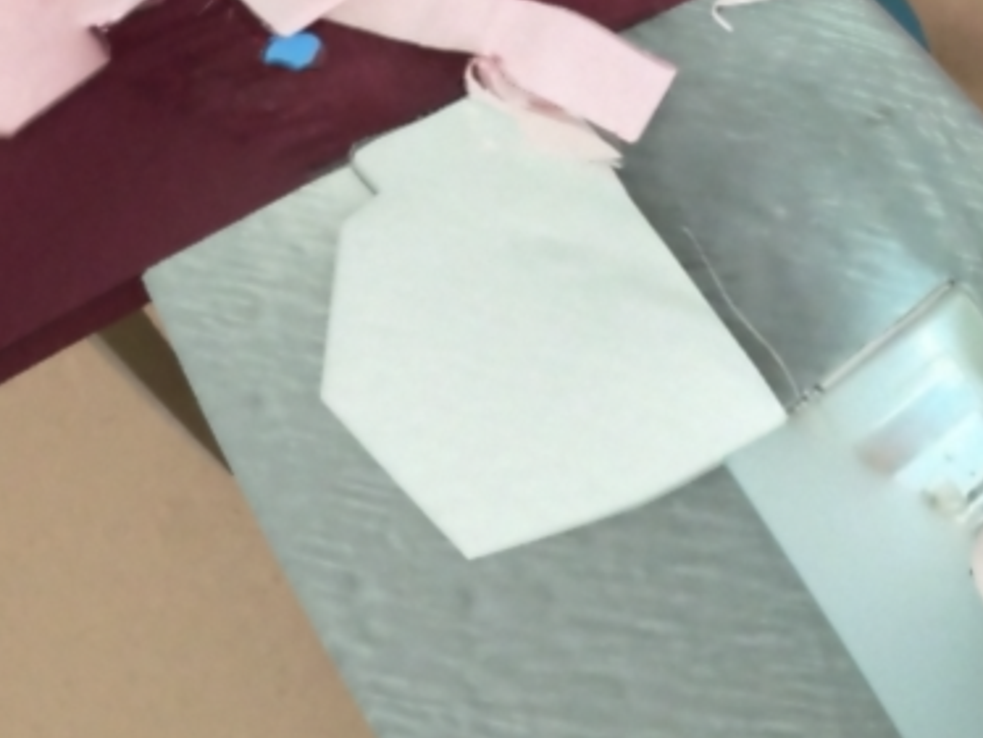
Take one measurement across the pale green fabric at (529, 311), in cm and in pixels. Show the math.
True size ≈ 17.0 cm
Edge pixels: (355, 437), (649, 226)
Size in pixels = √((649 − 355)² + (437 − 226)²) = 362 px
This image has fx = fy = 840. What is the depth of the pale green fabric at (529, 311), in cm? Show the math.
Distance = focal length × true size / size in pixels = 840 × 17.0 / 362 = 39.4 cm
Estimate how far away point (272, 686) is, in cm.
103.4
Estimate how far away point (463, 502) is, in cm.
34.2
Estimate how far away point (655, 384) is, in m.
0.357
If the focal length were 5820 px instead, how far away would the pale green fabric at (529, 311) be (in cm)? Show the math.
Distance = focal length × true size / size in pixels = 5820 × 17.0 / 362 = 273.3 cm
